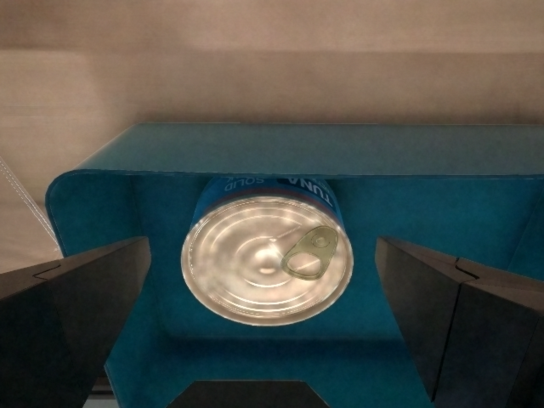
- offset to the spot at [141, 172], gripper frame (cm; positive means left and down and forward): [4.4, -2.1, 1.5]
- the blue tuna can at [275, 252] axial distance ahead of gripper (cm): 4.9
- claw tip to the spot at [538, 45] distance (cm): 16.3
- distance from fingertips to the spot at [294, 72] (cm): 9.5
- planar TCP move to the blue tuna can at [275, 252] (cm; use signs: + is left and down): [-0.5, 3.5]
